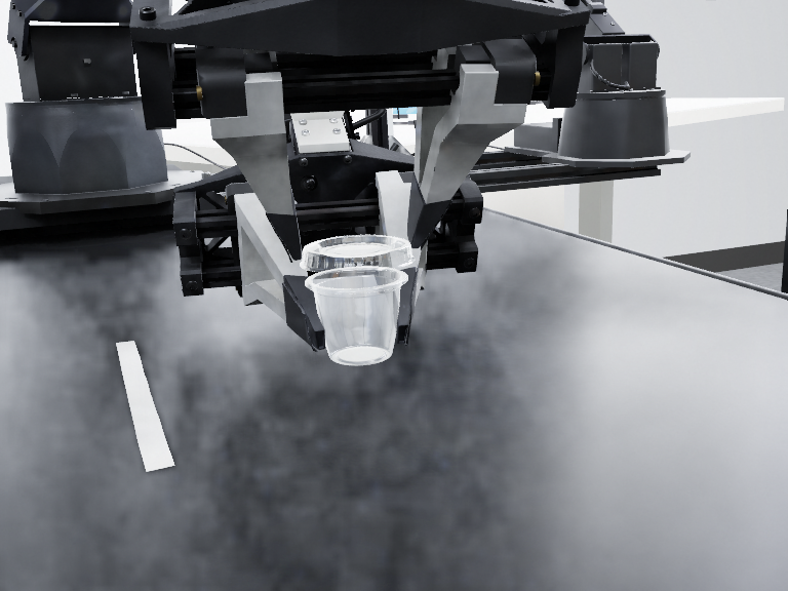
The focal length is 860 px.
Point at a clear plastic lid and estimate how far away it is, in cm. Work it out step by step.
Location: (371, 246)
Endpoints: (302, 253), (412, 253)
Size in pixels = 412 - 302 = 110 px
Actual size ≈ 4.4 cm
Depth = focal length · actual size / size in pixels = 860 · 4.4 / 110 = 34.4 cm
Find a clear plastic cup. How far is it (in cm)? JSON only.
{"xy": [360, 321], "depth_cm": 35.1}
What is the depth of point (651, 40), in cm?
88.7
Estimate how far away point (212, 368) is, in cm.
36.6
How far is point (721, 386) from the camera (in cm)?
32.5
